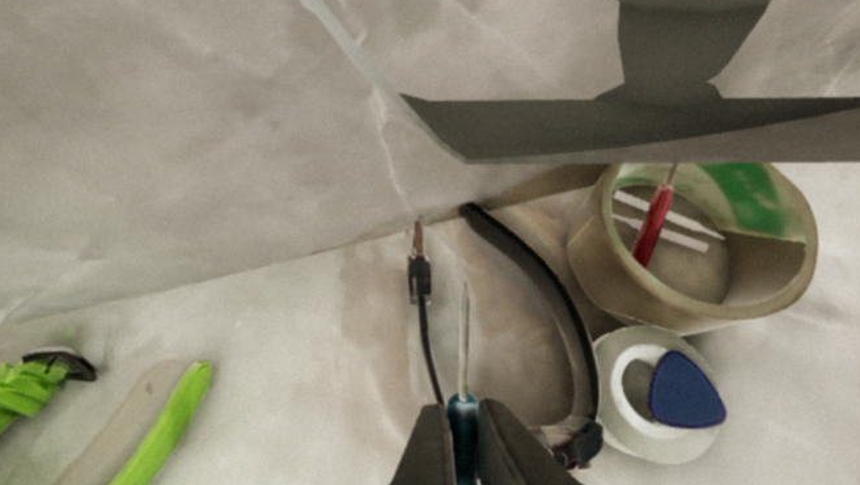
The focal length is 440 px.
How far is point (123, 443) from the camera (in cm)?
19.8
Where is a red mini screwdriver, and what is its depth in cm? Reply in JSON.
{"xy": [653, 232], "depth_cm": 20.0}
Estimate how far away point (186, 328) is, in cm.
21.8
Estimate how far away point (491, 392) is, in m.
0.200
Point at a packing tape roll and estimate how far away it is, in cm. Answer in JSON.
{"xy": [772, 202], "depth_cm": 19.1}
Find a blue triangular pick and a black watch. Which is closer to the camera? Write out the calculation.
Blue triangular pick: pixel (669, 399), depth: about 17.8 cm
Black watch: pixel (588, 435), depth: about 15.7 cm
Depths: 15.7 < 17.8
Answer: black watch
